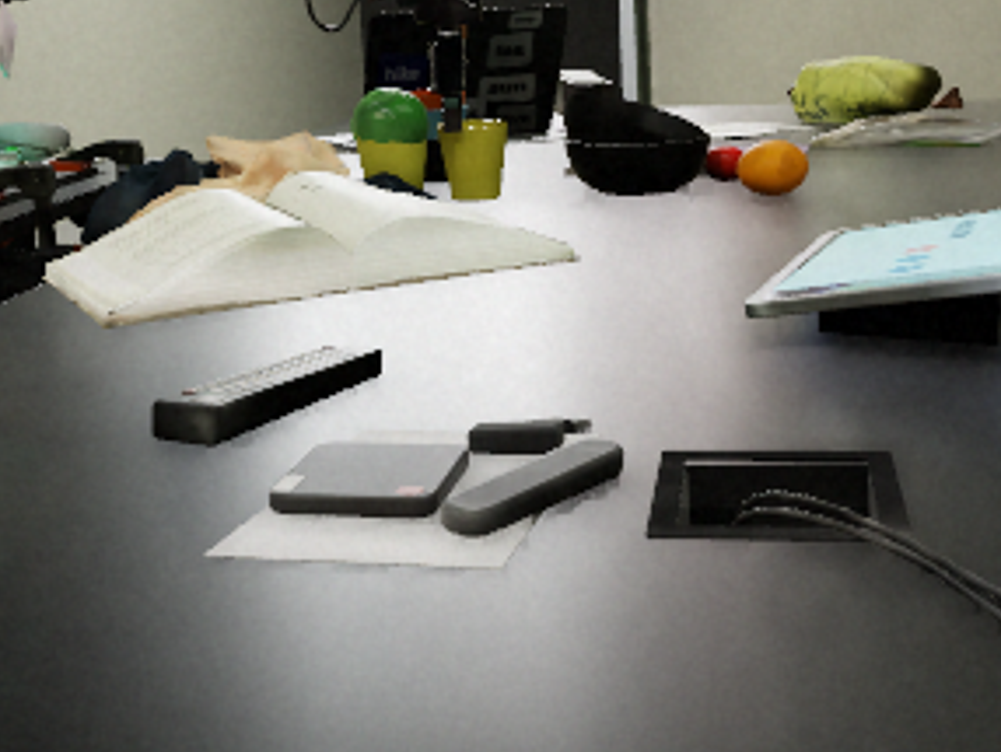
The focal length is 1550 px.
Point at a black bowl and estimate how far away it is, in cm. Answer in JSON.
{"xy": [631, 169], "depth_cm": 167.2}
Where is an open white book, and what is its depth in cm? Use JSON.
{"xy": [190, 236], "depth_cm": 126.1}
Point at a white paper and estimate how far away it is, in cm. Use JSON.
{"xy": [316, 533], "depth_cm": 70.3}
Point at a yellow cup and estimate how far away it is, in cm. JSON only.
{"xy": [477, 176], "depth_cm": 169.0}
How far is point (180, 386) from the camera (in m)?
0.972
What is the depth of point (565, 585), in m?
0.639
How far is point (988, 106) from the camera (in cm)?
258.6
